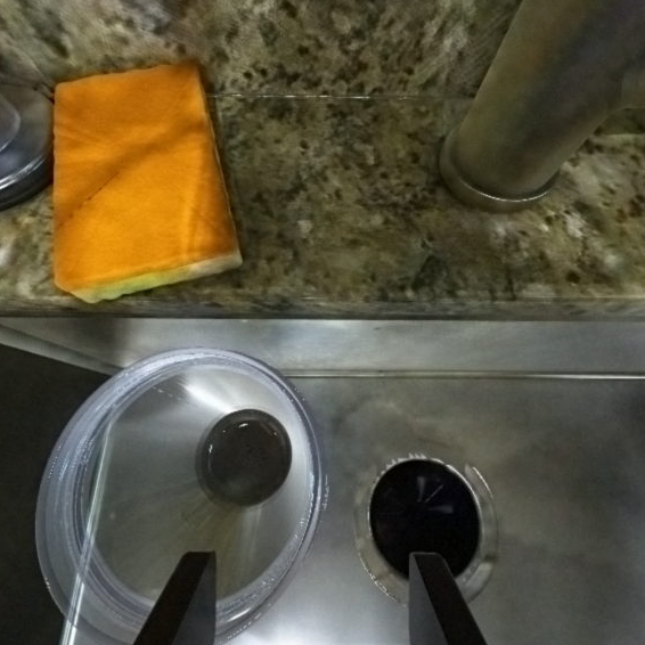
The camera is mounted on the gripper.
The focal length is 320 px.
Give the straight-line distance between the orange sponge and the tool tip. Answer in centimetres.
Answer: 15.7 cm
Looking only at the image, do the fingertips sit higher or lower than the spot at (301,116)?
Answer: Lower
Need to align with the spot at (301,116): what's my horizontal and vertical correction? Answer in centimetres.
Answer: Left by 0.7 cm, up by 17.2 cm
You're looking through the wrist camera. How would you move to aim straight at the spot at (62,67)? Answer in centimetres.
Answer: Left by 13.1 cm, up by 19.2 cm
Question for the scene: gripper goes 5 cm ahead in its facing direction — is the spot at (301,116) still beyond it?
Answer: Yes
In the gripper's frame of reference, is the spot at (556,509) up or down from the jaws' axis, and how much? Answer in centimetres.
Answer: Down by 9.0 cm
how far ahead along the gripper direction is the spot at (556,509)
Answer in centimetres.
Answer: 17.9 cm
